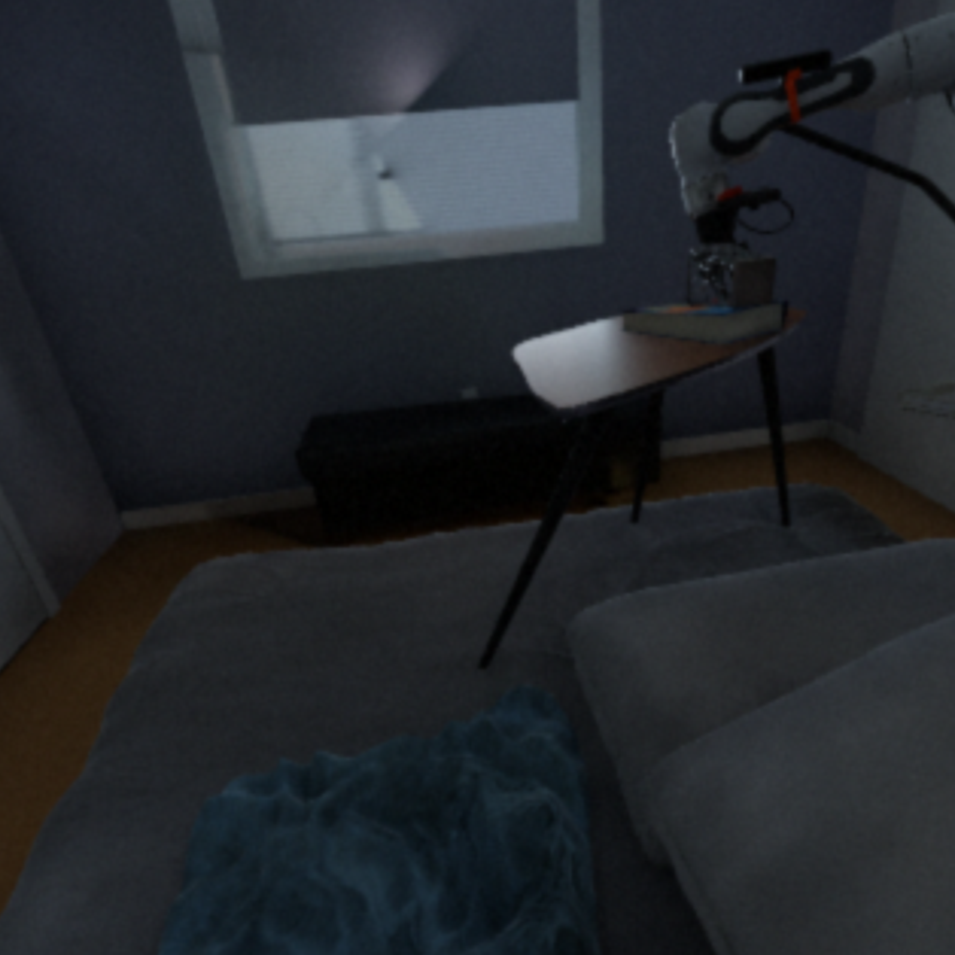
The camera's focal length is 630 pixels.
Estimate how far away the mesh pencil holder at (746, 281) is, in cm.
103.8
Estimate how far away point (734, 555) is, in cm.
132.9
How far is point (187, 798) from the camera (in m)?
0.866
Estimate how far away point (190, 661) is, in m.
1.127
